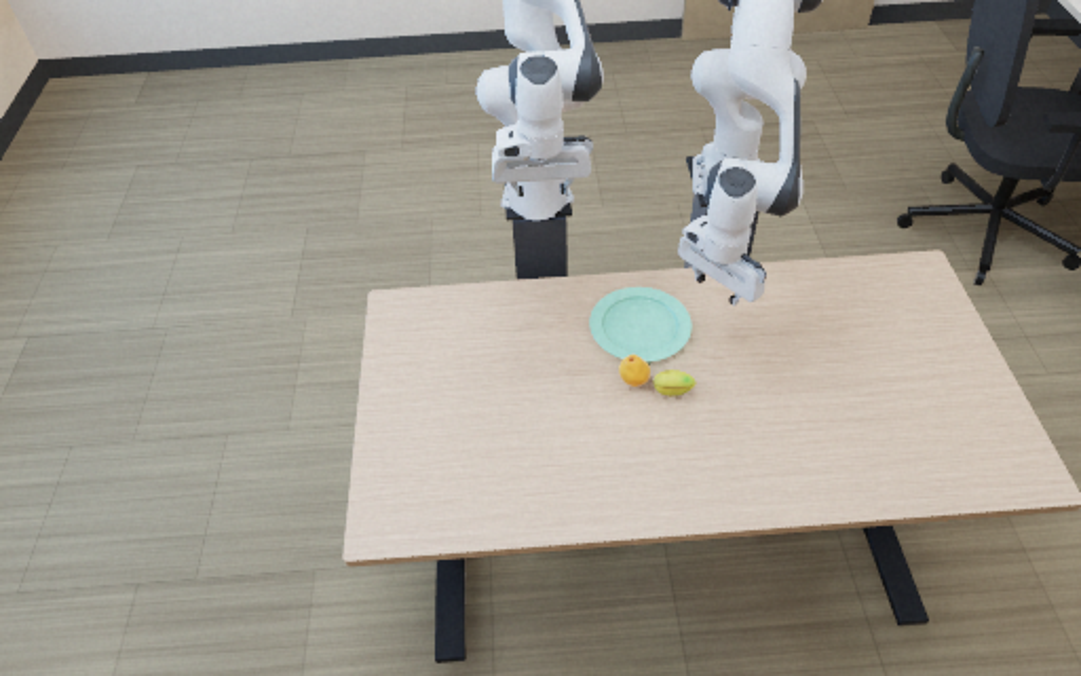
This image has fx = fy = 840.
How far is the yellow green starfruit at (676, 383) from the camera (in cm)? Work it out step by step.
Actual size ~ 9.5 cm
Opposite edges: (654, 383), (696, 383)
Size in pixels = 696 - 654 = 42 px
Depth = focal length * actual size / size in pixels = 840 * 9.5 / 42 = 190.0 cm
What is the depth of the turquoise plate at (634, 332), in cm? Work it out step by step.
Actual size ~ 24.8 cm
Opposite edges: (589, 324), (691, 324)
Size in pixels = 691 - 589 = 102 px
Depth = focal length * actual size / size in pixels = 840 * 24.8 / 102 = 204.2 cm
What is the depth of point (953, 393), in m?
1.882
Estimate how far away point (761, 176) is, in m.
1.619
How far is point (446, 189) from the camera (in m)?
3.510
